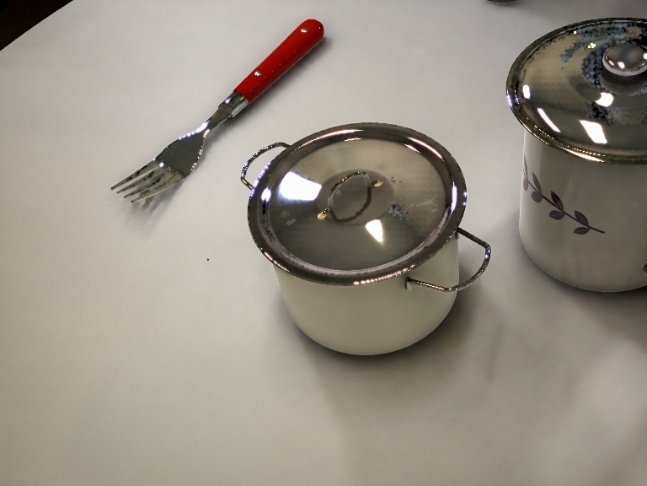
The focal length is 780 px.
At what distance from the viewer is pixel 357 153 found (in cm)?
37.1

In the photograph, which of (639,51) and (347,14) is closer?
(639,51)

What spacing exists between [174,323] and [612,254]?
0.220m

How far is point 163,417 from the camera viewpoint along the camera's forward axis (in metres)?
0.372

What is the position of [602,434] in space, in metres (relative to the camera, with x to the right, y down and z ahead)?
(0.120, 0.082, 0.334)

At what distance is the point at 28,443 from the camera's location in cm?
37.4

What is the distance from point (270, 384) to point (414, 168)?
0.124m

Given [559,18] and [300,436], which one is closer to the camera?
[300,436]

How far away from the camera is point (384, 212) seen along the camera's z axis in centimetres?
34.2

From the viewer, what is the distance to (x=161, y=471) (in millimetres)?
354

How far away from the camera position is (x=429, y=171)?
35.7 centimetres

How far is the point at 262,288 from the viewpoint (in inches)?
16.23

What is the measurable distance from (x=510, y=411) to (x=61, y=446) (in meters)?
0.211

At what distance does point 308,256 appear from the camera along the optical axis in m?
0.336

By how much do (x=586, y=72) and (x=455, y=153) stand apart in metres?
0.137

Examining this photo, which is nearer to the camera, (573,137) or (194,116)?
(573,137)

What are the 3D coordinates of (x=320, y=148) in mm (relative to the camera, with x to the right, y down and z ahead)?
(-1, -46, 379)
